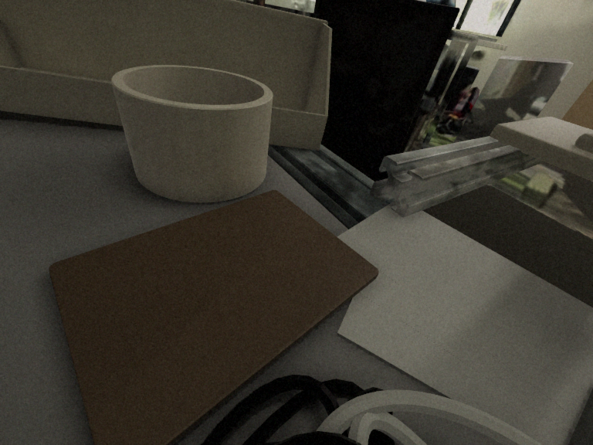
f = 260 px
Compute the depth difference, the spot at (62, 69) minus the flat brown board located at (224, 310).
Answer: ~148 mm
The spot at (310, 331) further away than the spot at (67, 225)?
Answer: Nope
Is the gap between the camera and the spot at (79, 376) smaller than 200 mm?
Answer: Yep
